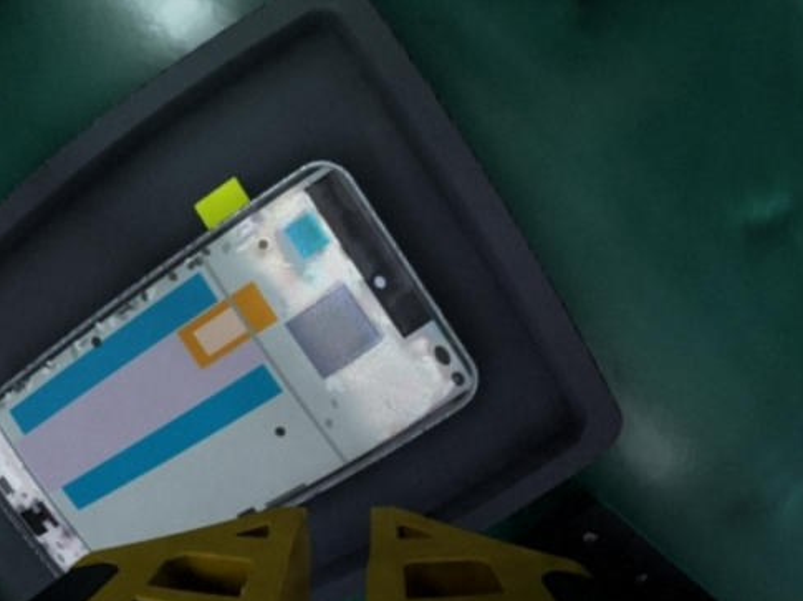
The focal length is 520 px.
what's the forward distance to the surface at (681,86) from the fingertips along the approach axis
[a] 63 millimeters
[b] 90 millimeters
[b] 90 millimeters
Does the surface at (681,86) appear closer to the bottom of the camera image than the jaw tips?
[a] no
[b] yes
[a] no
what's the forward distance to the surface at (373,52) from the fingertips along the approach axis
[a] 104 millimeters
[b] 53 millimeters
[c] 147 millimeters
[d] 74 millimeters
[d] 74 millimeters
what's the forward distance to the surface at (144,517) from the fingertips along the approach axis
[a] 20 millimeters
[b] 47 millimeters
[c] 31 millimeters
[b] 47 millimeters
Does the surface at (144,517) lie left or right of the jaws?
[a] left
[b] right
[a] left
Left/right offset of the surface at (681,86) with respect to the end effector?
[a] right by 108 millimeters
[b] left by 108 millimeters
[a] right by 108 millimeters
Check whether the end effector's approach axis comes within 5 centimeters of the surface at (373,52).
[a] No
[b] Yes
[a] No
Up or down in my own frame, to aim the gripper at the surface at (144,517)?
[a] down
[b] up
[a] down
